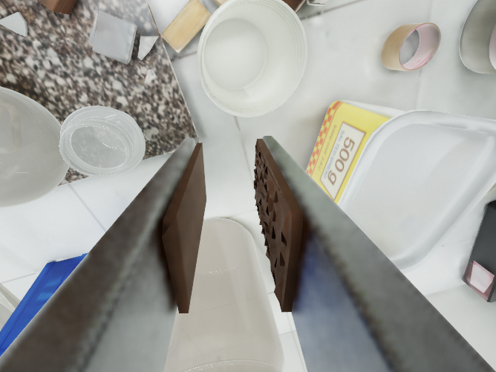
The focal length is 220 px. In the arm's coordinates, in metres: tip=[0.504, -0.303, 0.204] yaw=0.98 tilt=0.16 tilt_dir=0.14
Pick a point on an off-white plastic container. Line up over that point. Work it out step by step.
Off-white plastic container: pixel (258, 53)
Spot straight below the gripper: (213, 104)
Gap right in the picture ~ 0.035 m
Gap up in the picture ~ 0.036 m
Picture right, in the arm's axes = (cos(yaw), sin(yaw)) = (cos(0.98), sin(0.98)) = (0.557, 0.830)
Picture up, in the arm's axes = (-sin(yaw), cos(yaw)) = (-0.830, 0.557)
Move = gap right * picture right + gap up * picture up = 0.035 * (0.557, 0.830) + 0.036 * (-0.830, 0.557) = (-0.010, 0.049) m
New position = tip + move = (0.504, -0.303) + (-0.010, 0.049) = (0.494, -0.254) m
Length of the move = sqrt((-0.010)**2 + 0.049**2) = 0.050 m
Lined up to begin with (within 0.02 m)? 0.050 >= 0.02, so no
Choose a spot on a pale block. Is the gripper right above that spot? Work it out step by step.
Pale block: pixel (173, 33)
Spot straight below the gripper: (213, 104)
Gap right in the picture ~ -0.023 m
Gap up in the picture ~ 0.048 m
Picture right, in the arm's axes = (cos(yaw), sin(yaw)) = (cos(0.98), sin(0.98)) = (0.557, 0.830)
Picture up, in the arm's axes = (-sin(yaw), cos(yaw)) = (-0.830, 0.557)
Move = gap right * picture right + gap up * picture up = -0.023 * (0.557, 0.830) + 0.048 * (-0.830, 0.557) = (-0.053, 0.008) m
New position = tip + move = (0.504, -0.303) + (-0.053, 0.008) = (0.451, -0.295) m
Length of the move = sqrt((-0.053)**2 + 0.008**2) = 0.054 m
Lined up (within 0.02 m)? 0.054 >= 0.02, so no
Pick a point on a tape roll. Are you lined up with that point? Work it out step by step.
Tape roll: pixel (427, 42)
Spot straight below the gripper: (213, 104)
Gap right in the picture ~ 0.161 m
Gap up in the picture ~ 0.038 m
Picture right, in the arm's axes = (cos(yaw), sin(yaw)) = (cos(0.98), sin(0.98)) = (0.557, 0.830)
Picture up, in the arm's axes = (-sin(yaw), cos(yaw)) = (-0.830, 0.557)
Move = gap right * picture right + gap up * picture up = 0.161 * (0.557, 0.830) + 0.038 * (-0.830, 0.557) = (0.058, 0.155) m
New position = tip + move = (0.504, -0.303) + (0.058, 0.155) = (0.562, -0.148) m
Length of the move = sqrt(0.058**2 + 0.155**2) = 0.165 m
Lined up (within 0.02 m)? 0.165 >= 0.02, so no
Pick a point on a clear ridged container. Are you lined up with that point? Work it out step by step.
Clear ridged container: pixel (94, 140)
Spot straight below the gripper: (213, 104)
Gap right in the picture ~ -0.088 m
Gap up in the picture ~ -0.016 m
Picture right, in the arm's axes = (cos(yaw), sin(yaw)) = (cos(0.98), sin(0.98)) = (0.557, 0.830)
Picture up, in the arm's axes = (-sin(yaw), cos(yaw)) = (-0.830, 0.557)
Move = gap right * picture right + gap up * picture up = -0.088 * (0.557, 0.830) + (-0.016) * (-0.830, 0.557) = (-0.036, -0.082) m
New position = tip + move = (0.504, -0.303) + (-0.036, -0.082) = (0.468, -0.385) m
Length of the move = sqrt((-0.036)**2 + (-0.082)**2) = 0.090 m
Lined up (within 0.02 m)? 0.090 >= 0.02, so no
